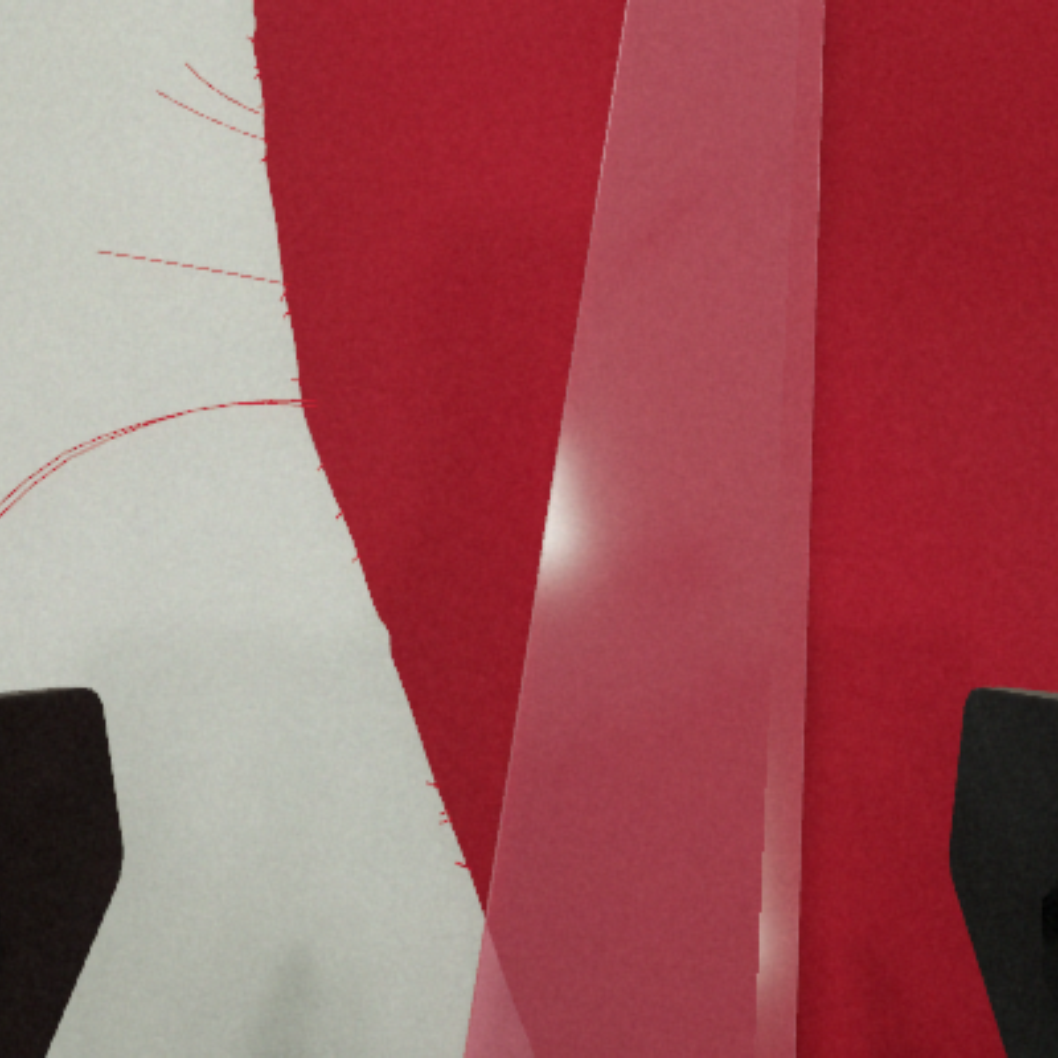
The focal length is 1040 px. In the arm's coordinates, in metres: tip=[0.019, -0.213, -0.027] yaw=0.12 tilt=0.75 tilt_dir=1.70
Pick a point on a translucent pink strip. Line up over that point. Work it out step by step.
Translucent pink strip: pixel (646, 871)
Where the gripper would land: (560, 882)
Offset right in the image ≈ 0.010 m
Offset up in the image ≈ 0.001 m
Image right, in the arm's axes = (cos(yaw), sin(yaw)) = (cos(0.12), sin(0.12)) = (0.993, 0.120)
Image up, in the arm's axes = (-sin(yaw), cos(yaw)) = (-0.120, 0.993)
Move = offset right × image right + offset up × image up = 0.010 × (0.993, 0.120) + 0.001 × (-0.120, 0.993) = (0.010, 0.002) m
New position = tip + move = (0.019, -0.213) + (0.010, 0.002) = (0.029, -0.211) m
Distance to move = √(0.010² + 0.002²) = 0.010 m
Lined up before moving (within 0.02 m)? 0.010 < 0.02, so yes
